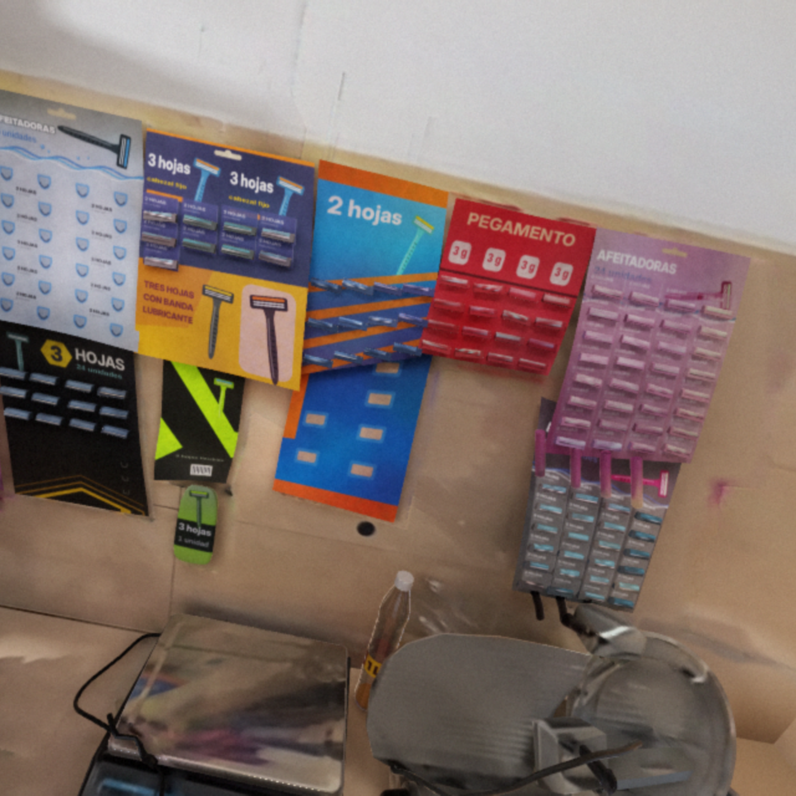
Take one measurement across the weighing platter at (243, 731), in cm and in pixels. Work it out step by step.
Real span ≈ 33.0 cm
Edges: (137, 682), (345, 725)
Apparent span = √((345 − 137)² + (725 − 682)²) = 212 px
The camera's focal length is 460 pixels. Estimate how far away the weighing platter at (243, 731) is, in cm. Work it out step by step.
Depth = focal length × real span / apparent span = 460 × 33.0 / 212 = 71.6 cm
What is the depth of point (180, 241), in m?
0.625
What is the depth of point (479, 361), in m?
0.669
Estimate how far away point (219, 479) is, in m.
0.774
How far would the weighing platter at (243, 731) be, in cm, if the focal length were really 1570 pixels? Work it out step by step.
Depth = focal length × real span / apparent span = 1570 × 33.0 / 212 = 244.4 cm
